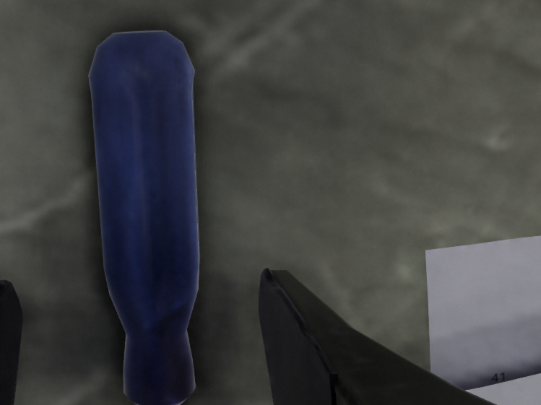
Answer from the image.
- How far is the fingertip position from the spot at pixel <115, 326>?
a. 8.6 centimetres b. 3.9 centimetres c. 2.6 centimetres d. 5.8 centimetres
- b. 3.9 centimetres
- Sideways move to line up with the spot at pixel <77, 242>, please.
- 1.2 centimetres left
- From the camera, how far is the spot at pixel <274, 198>?
a. 24.8 centimetres b. 17.1 centimetres c. 35.9 centimetres
- b. 17.1 centimetres
- Gripper needs to go left or right to reach the spot at pixel <274, 198>?
a. left b. right
- b. right
- Forward distance along the tool axis, fingertips to the spot at pixel <77, 242>?
- 2.3 centimetres
